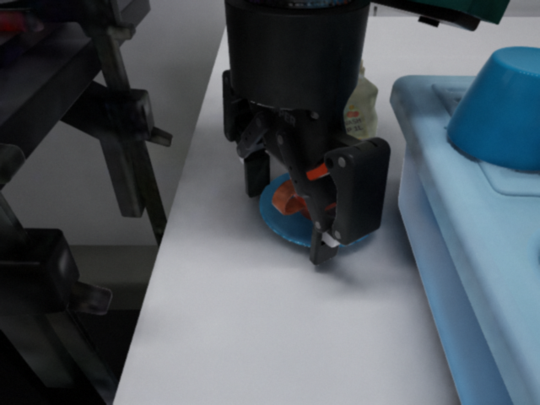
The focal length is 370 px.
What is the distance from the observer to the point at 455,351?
19.2 cm

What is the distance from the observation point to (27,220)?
1199 millimetres

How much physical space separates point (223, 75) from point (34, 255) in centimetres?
16.7

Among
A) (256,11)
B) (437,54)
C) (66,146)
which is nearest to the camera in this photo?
(256,11)

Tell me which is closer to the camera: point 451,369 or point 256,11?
point 256,11

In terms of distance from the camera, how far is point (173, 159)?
1.037 metres

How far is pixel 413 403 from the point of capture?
19.5cm

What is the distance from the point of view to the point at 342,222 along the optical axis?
0.661 ft

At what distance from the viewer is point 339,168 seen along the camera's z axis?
0.187 meters

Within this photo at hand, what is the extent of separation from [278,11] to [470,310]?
0.533ft

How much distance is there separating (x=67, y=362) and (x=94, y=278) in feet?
3.349

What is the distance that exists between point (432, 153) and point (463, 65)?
472mm

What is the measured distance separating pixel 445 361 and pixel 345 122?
212mm

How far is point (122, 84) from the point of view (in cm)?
31.7

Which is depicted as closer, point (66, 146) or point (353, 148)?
point (353, 148)

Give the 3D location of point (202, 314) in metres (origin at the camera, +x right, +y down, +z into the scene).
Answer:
(-0.044, 0.072, 0.235)

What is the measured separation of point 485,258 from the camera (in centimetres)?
13.9

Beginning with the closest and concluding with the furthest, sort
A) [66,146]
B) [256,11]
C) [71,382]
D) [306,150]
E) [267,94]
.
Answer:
[256,11] < [267,94] < [306,150] < [71,382] < [66,146]

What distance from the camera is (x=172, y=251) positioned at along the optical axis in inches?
10.89

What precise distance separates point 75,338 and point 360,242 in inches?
8.29

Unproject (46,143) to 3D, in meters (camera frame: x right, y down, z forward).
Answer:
(-0.612, -0.163, 1.002)

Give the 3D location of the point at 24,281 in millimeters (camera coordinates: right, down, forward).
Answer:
(-121, 39, 180)

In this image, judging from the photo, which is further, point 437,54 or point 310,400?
point 437,54
